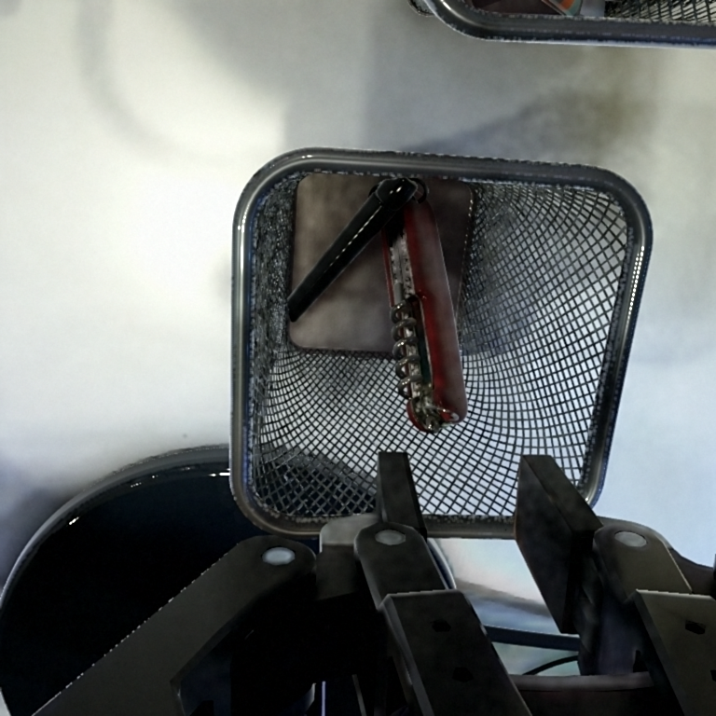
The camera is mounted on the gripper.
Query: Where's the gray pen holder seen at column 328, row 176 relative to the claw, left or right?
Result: left
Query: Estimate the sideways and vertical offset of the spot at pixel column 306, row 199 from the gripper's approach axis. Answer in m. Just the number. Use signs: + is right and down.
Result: -0.039, -0.061
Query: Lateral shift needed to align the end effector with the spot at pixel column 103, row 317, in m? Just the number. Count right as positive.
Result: -0.117
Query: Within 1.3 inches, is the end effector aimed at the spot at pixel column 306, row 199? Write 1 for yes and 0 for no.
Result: 0
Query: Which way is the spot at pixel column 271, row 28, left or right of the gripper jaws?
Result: left
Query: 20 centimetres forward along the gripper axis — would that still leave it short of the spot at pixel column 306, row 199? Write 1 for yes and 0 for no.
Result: 0
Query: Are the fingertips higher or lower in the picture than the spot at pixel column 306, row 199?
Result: lower
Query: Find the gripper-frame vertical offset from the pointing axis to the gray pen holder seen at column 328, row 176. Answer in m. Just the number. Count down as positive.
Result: -0.069
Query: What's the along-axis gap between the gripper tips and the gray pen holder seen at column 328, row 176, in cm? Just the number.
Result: 11.8
